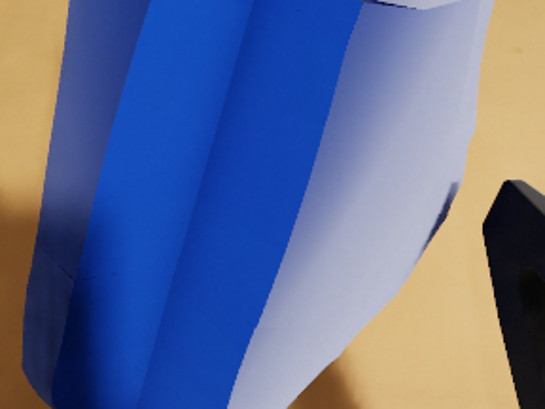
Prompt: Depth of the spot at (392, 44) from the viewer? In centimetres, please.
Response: 7.3 centimetres.

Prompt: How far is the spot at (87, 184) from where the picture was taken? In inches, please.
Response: 3.1 inches.

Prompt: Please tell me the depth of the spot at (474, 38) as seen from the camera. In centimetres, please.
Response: 10.5 centimetres.

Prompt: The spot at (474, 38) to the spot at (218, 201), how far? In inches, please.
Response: 2.1 inches.

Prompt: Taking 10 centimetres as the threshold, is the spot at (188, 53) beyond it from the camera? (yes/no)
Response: No.

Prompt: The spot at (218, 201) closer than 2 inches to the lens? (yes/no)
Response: No.

